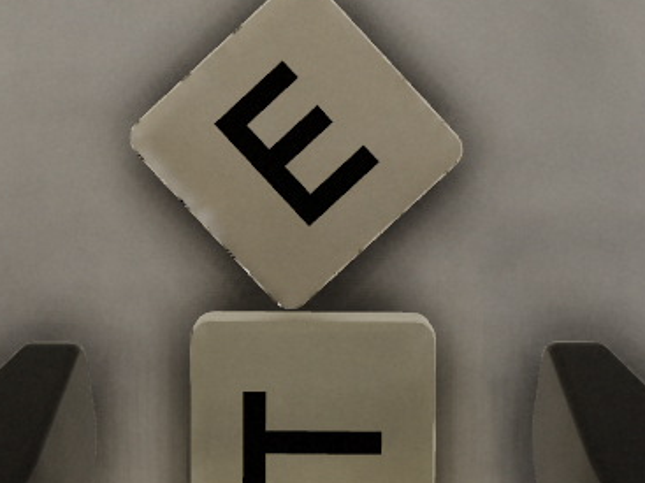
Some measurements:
> point x=266, y=387 further than 40 millimeters from cam
[A] No [B] Yes
B
> Quick check: how far is point x=180, y=308 from point x=157, y=427?
10 millimeters
> I want to know how far point x=336, y=345 is from the camera.
[A] 545 millimeters [B] 88 millimeters [C] 297 millimeters [D] 162 millimeters
B
